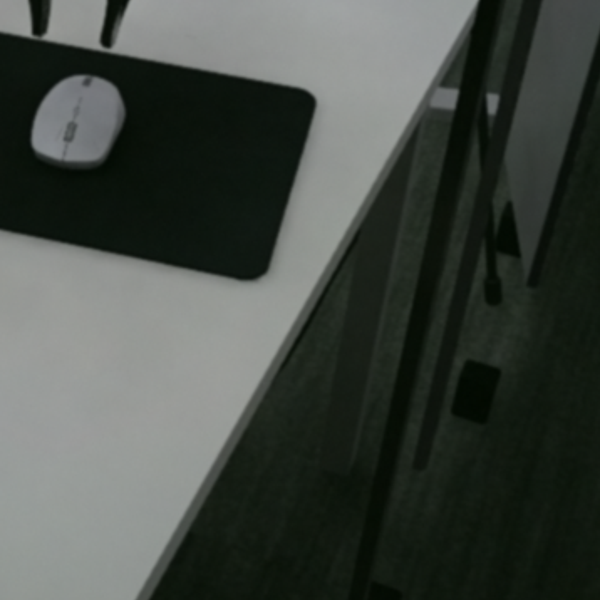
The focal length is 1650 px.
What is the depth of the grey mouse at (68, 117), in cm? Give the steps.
True size ≈ 6.0 cm
Edges: (41, 104), (114, 140)
Size in pixels = √((114 - 41)² + (140 - 104)²) = 81 px
Depth = focal length × true size / size in pixels = 1650 × 6.0 / 81 = 122.2 cm
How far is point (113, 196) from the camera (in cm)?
117.1
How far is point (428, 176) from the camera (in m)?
2.483
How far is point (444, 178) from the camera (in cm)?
117.9
